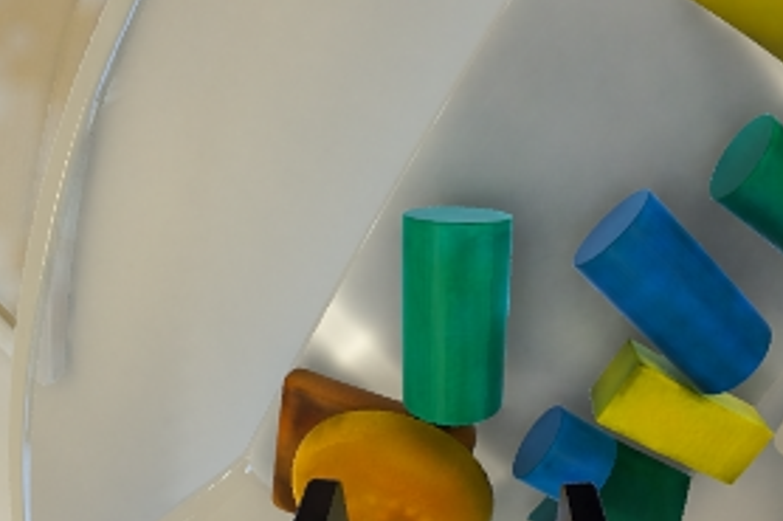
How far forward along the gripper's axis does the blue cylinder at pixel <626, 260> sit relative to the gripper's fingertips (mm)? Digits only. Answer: 45
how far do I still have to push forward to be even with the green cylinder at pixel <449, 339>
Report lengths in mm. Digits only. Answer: 48
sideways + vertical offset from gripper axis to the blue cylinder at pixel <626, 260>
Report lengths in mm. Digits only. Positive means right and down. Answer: 44, -39
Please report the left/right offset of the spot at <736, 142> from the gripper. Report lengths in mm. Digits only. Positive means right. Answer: 86
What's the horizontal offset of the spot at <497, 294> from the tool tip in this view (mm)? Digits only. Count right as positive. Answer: 12
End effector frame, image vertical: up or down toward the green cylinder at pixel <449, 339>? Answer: up
